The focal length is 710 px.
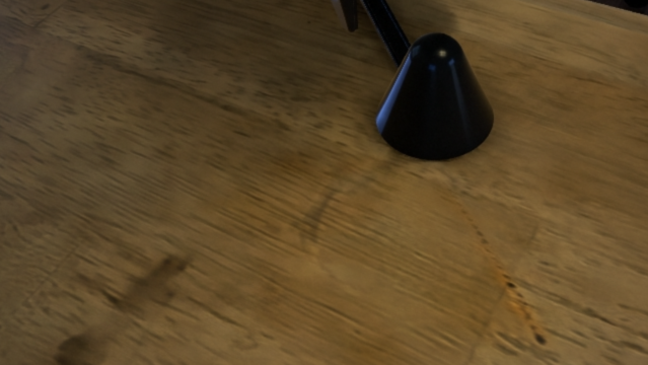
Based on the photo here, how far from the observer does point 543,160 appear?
0.21 m

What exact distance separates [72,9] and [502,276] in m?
0.20

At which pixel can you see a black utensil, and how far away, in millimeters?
(448, 116), 203 millimeters

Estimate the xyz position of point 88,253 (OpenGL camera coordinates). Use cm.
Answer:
(-6.6, -2.0, -20.3)

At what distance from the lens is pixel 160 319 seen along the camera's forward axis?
0.19 meters

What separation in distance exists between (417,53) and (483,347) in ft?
0.27

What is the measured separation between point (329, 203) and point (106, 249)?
0.210ft

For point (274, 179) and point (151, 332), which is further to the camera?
point (274, 179)

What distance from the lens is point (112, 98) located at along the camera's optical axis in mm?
243

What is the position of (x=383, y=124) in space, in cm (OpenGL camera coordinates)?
(1.8, 1.8, -21.6)

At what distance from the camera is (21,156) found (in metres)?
0.23

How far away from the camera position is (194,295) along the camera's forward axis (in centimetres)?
19.0

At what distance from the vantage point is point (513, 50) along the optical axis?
0.24 m

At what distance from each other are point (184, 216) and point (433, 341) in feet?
0.27

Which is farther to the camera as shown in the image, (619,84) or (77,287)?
(619,84)

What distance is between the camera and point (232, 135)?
0.23 m

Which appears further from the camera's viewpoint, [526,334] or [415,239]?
[415,239]

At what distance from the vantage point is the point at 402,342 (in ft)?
0.57
